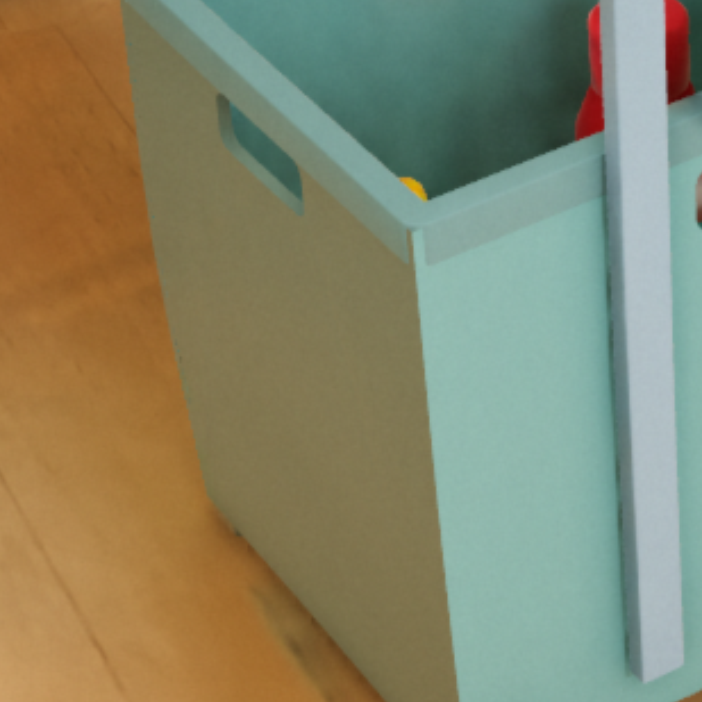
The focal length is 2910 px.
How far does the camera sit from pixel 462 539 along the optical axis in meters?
1.36

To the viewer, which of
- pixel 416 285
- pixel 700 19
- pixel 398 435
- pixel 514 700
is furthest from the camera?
pixel 700 19

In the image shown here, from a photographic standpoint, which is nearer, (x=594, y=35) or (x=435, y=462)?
(x=435, y=462)

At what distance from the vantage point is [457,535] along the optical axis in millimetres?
1355

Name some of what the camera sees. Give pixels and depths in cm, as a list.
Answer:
- green crate [560, 337]: 132.2 cm

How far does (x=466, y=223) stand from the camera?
1.26m

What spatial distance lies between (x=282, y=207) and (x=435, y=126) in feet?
0.83

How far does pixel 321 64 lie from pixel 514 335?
0.951ft

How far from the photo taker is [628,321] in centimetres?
131.6

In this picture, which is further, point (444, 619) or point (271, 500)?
point (271, 500)

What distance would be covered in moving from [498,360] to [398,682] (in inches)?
9.79

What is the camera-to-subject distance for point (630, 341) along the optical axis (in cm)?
132.3

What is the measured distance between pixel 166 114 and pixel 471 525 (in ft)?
0.89

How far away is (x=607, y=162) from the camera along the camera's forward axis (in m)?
1.27

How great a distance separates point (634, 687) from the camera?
148.0 centimetres

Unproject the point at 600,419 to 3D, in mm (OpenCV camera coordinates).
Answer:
(118, 32, 1364)

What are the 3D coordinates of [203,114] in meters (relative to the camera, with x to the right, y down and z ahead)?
(-0.071, -0.114, 1.417)

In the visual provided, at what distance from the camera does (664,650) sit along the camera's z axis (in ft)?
4.76
